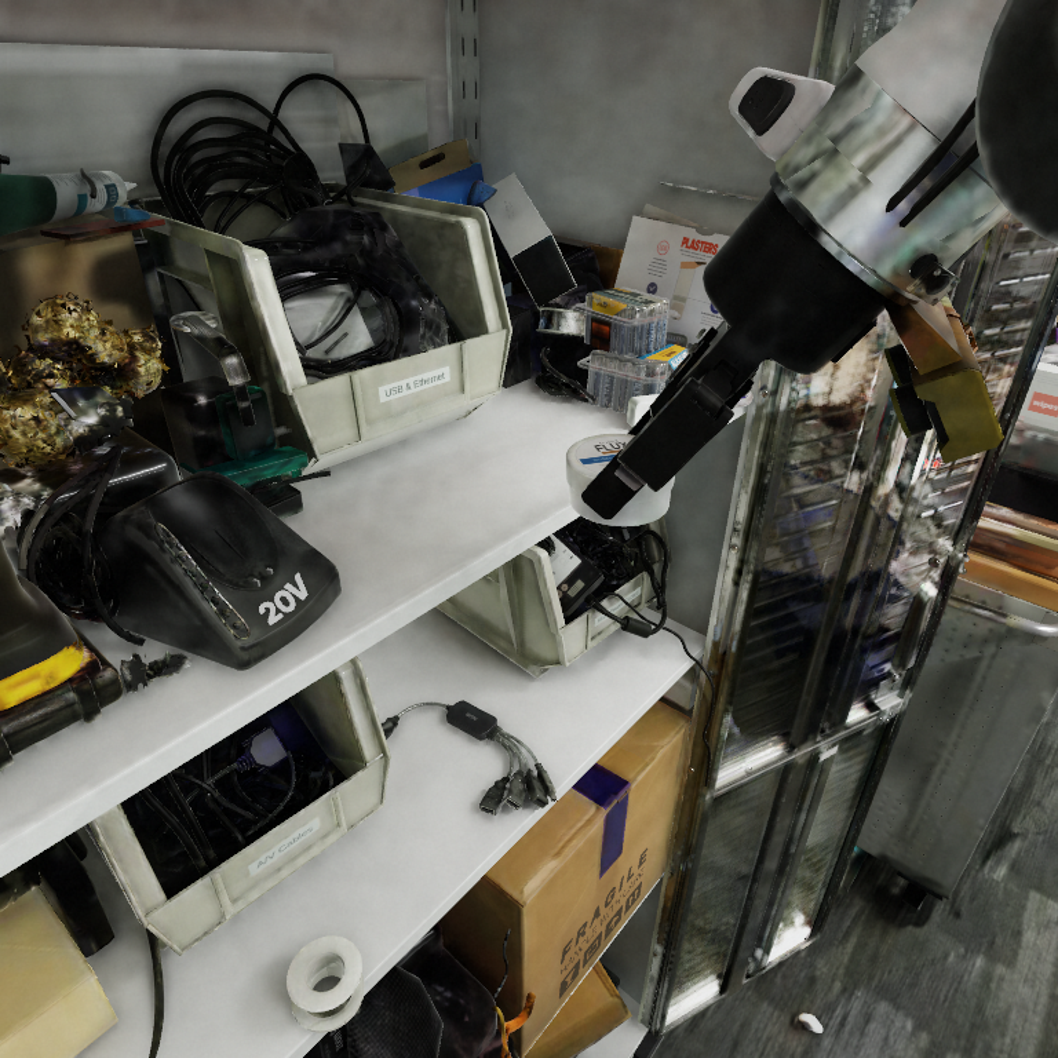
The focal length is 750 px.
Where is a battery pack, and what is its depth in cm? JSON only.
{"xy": [624, 314], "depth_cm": 65.7}
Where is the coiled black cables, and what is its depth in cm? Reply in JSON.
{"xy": [299, 166], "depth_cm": 65.2}
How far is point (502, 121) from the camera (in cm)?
82.1
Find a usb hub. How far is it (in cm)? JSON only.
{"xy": [542, 785], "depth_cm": 70.8}
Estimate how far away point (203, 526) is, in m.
0.415
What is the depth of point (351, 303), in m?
0.616
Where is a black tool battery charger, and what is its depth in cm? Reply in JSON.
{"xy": [190, 572], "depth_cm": 37.8}
